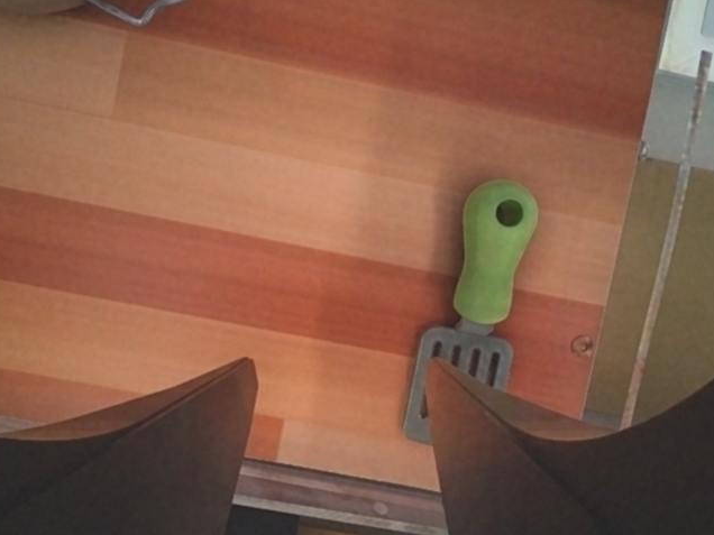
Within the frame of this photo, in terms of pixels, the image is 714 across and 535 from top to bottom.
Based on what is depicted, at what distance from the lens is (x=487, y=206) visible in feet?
0.520

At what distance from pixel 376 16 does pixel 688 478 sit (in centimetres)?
17.1

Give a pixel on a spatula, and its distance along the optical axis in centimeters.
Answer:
[490, 249], 16.0 centimeters

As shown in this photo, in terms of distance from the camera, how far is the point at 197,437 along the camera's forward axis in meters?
0.092

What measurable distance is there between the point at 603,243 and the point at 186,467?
0.153 m

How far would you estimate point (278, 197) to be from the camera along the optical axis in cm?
17.4

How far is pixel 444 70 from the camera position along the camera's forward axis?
6.87 inches

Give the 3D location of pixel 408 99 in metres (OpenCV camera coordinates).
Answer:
(0.017, -0.057, 0.174)

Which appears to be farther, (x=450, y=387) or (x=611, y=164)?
(x=611, y=164)

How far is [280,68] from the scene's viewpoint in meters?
0.172

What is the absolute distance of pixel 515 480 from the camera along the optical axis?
6.5cm

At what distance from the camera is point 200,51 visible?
17.1 centimetres

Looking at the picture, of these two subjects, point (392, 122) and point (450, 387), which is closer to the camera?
point (450, 387)

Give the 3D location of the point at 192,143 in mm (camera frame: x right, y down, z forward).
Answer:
(-55, -42, 172)

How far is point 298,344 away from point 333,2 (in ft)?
0.381

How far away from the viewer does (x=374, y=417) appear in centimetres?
17.9

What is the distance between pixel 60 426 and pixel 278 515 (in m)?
0.499
